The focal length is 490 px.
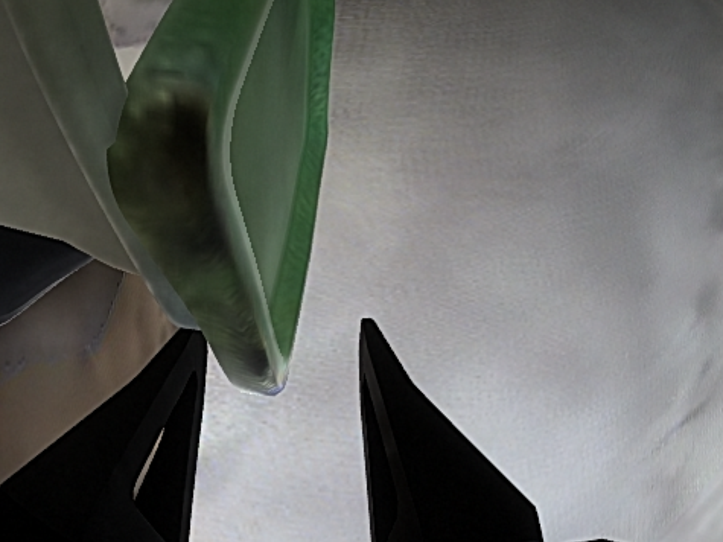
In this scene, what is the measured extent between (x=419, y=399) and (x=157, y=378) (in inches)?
2.19

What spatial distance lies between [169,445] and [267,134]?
0.276 feet

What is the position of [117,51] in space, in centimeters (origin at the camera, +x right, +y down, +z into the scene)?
(-9.1, -8.2, 15.6)

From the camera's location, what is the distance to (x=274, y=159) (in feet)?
0.434

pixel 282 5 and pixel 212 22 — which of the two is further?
pixel 282 5

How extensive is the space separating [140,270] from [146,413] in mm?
32

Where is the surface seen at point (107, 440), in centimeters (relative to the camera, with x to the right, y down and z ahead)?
(-4.5, 3.2, 7.8)

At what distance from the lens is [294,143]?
0.163 metres

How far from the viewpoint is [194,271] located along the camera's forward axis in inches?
2.78

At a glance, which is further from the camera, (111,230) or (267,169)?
(267,169)

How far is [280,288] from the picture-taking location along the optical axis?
15.6 centimetres

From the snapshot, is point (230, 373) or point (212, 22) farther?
point (230, 373)

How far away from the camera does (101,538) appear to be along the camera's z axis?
64 mm

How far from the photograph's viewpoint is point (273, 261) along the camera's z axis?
144mm

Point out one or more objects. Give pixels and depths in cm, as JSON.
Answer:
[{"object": "green lid", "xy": [250, 186], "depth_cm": 10.9}]

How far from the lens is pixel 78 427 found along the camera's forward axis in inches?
3.15

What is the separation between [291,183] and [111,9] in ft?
0.321

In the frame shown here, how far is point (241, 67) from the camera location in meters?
0.063
